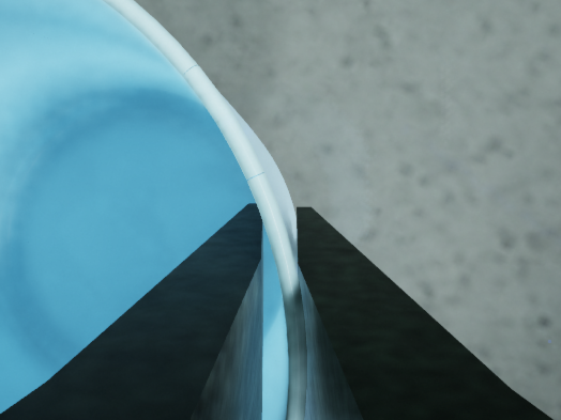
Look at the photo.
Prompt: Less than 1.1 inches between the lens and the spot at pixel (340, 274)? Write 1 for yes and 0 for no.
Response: 0

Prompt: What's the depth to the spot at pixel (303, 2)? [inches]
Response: Approx. 7.3 inches

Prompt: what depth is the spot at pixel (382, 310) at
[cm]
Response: Approx. 6.0 centimetres

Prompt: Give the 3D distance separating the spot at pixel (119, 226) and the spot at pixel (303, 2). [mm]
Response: Approx. 70 millimetres

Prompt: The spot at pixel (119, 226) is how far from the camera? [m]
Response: Approx. 0.153 metres

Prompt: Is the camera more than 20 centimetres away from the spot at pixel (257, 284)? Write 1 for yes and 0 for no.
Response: 0

